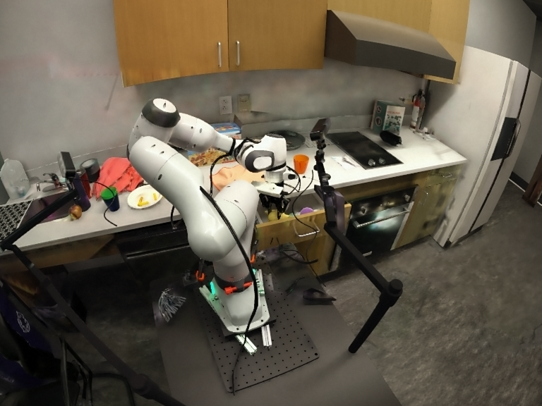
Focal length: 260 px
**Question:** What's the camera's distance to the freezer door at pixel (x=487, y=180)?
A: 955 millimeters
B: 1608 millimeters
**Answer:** B

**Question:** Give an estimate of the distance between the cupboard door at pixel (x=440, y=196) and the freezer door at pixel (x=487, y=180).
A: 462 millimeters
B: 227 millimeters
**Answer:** A

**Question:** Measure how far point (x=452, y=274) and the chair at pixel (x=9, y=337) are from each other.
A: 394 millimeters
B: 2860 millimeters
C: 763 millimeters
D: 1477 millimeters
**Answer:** B

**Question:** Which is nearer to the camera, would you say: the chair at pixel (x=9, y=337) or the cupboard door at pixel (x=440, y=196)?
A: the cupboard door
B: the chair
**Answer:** B

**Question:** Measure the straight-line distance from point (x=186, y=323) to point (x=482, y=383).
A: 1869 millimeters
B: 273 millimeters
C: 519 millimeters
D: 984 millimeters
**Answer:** A

